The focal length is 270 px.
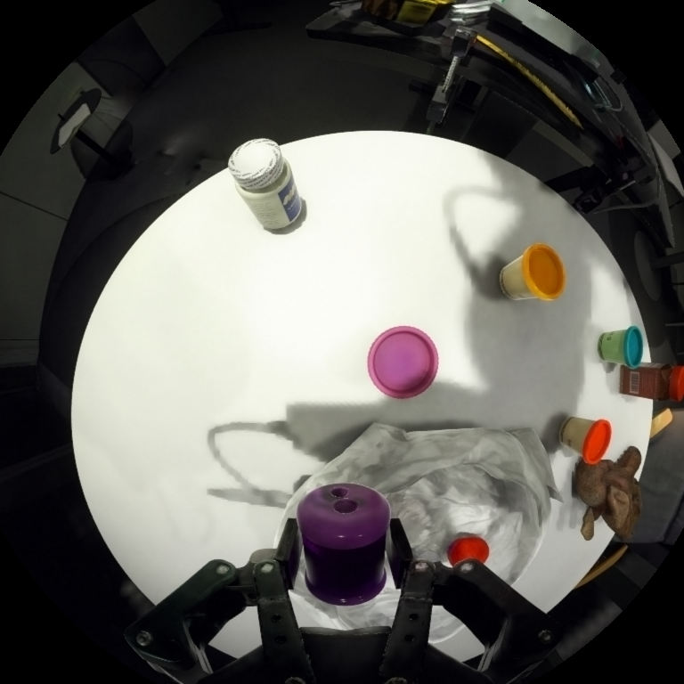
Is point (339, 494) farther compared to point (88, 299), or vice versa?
point (88, 299)

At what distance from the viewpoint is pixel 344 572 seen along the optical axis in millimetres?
91

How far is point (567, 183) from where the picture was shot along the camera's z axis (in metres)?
0.261

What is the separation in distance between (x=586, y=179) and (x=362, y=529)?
0.452 meters

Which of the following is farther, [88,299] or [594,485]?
[88,299]

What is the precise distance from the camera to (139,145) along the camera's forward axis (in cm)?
95.0

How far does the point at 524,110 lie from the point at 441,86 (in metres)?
0.150

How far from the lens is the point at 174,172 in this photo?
0.953m

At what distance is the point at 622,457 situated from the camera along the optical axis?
0.226 m

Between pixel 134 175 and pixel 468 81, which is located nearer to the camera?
pixel 468 81

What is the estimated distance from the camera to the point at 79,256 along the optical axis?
3.151ft

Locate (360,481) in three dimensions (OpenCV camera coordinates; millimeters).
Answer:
(14, 104, 181)

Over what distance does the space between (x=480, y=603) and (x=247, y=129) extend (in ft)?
5.005

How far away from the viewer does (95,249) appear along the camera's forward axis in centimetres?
96.0

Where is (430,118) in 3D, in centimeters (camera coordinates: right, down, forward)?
(10.5, -26.4, 22.7)

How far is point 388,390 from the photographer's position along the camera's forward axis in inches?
7.06

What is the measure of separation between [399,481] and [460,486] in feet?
0.340
